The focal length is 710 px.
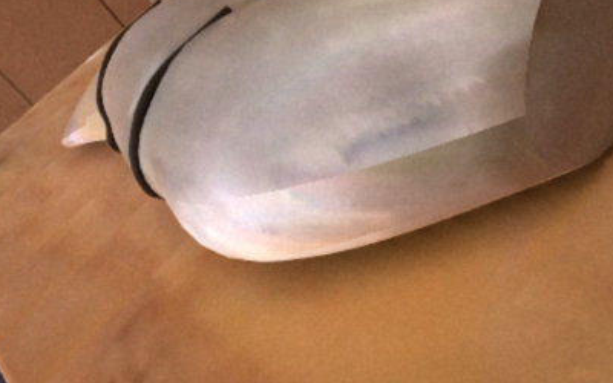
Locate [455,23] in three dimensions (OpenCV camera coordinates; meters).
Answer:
(0.023, -0.026, 0.110)

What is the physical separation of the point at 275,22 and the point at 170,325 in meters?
0.073

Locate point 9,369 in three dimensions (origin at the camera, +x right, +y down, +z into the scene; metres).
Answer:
(-0.080, 0.049, 0.198)

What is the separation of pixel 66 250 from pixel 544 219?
17.6 centimetres

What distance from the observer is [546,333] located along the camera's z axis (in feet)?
0.323

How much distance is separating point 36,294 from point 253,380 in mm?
125

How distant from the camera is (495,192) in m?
0.113

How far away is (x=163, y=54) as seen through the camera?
0.602 ft

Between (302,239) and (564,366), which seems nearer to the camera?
(564,366)

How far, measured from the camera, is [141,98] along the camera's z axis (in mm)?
173

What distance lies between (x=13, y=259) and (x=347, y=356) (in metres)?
0.190

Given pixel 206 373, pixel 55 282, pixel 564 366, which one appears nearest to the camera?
pixel 564 366

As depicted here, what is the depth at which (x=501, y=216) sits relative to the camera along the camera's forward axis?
12.3 cm

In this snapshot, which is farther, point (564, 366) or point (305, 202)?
point (305, 202)

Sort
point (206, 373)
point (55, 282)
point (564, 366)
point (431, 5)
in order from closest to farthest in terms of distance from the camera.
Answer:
point (564, 366) → point (431, 5) → point (206, 373) → point (55, 282)

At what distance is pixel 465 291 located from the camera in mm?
114

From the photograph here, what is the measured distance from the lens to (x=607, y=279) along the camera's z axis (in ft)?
0.324

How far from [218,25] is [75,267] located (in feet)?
0.329

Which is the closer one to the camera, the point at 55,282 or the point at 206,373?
the point at 206,373

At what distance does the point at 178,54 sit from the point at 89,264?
82 millimetres

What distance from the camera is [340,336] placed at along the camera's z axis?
125 mm

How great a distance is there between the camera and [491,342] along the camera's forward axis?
0.103m

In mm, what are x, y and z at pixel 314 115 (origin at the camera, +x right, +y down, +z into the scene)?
(1, -13, 119)
